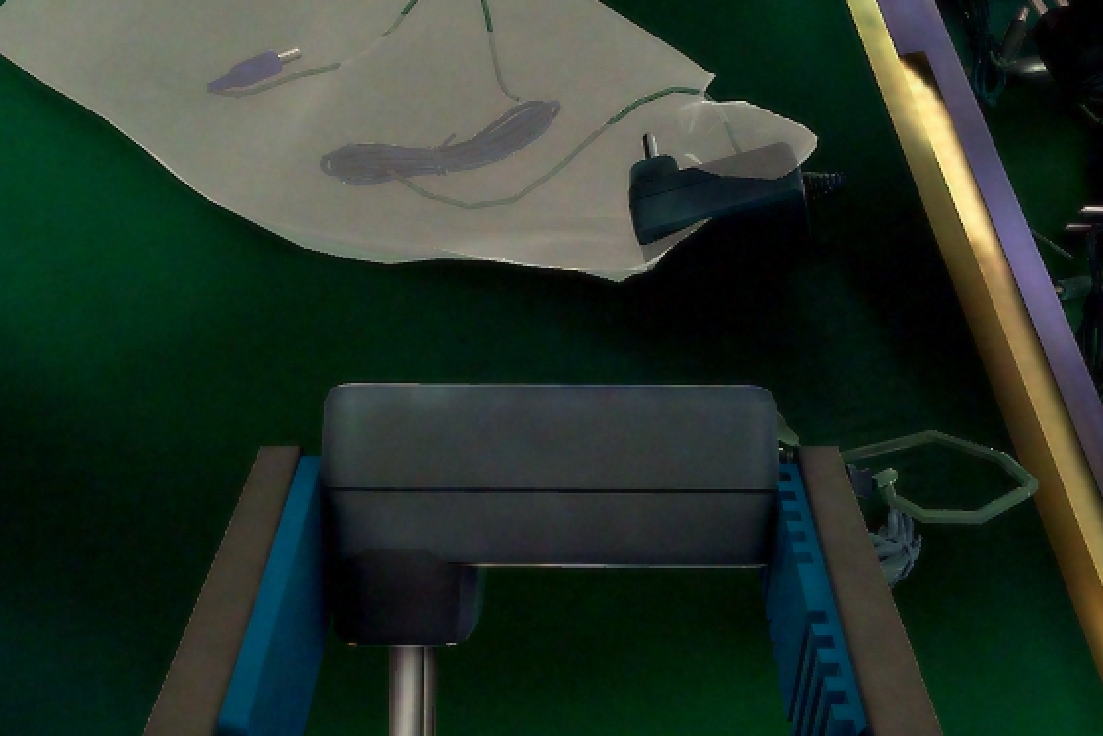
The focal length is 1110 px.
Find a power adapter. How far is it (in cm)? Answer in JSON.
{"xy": [500, 470], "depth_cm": 14.6}
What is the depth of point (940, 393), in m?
0.416
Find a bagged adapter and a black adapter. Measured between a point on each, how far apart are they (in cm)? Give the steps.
Bagged adapter: pixel (557, 111), depth ≈ 43.5 cm
Black adapter: pixel (1074, 44), depth ≈ 54.4 cm
Gap in the image plane ≈ 26.1 cm
Depth gap = 54.4 − 43.5 = 10.9 cm
Distance = √(gap in the image plane² + depth gap²) = √(26.1² + 10.9²) = 28.3 cm
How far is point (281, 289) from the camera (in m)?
0.433
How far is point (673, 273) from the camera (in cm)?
42.0
